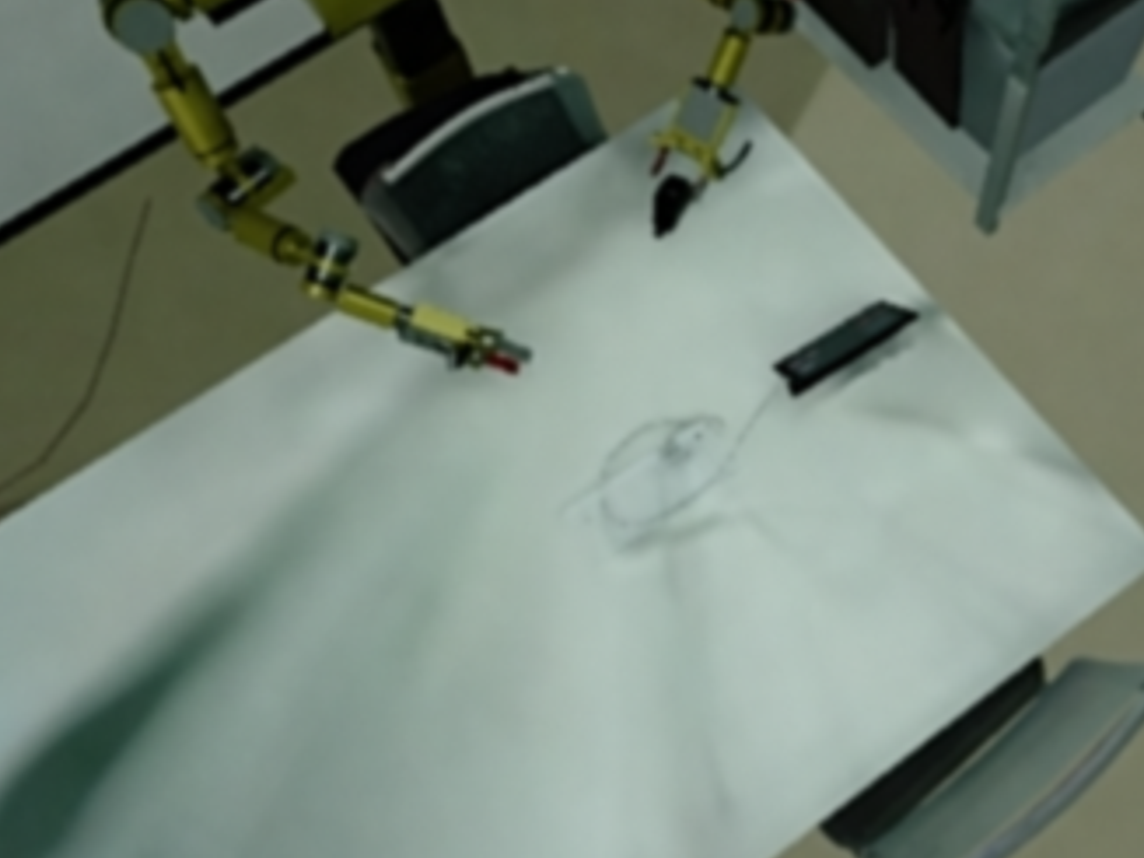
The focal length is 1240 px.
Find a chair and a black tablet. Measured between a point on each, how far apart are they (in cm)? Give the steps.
Chair: at (414, 183), depth ≈ 226.5 cm
Black tablet: at (816, 365), depth ≈ 203.5 cm
Gap across the image ≈ 77.5 cm
Depth gap = 226.5 - 203.5 = 23.0 cm
Distance = sqrt(gap across the image^2 + depth gap^2) = sqrt(77.5^2 + 23.0^2) = 80.8 cm
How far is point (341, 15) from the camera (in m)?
2.173
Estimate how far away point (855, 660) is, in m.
1.915
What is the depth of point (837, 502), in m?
2.027
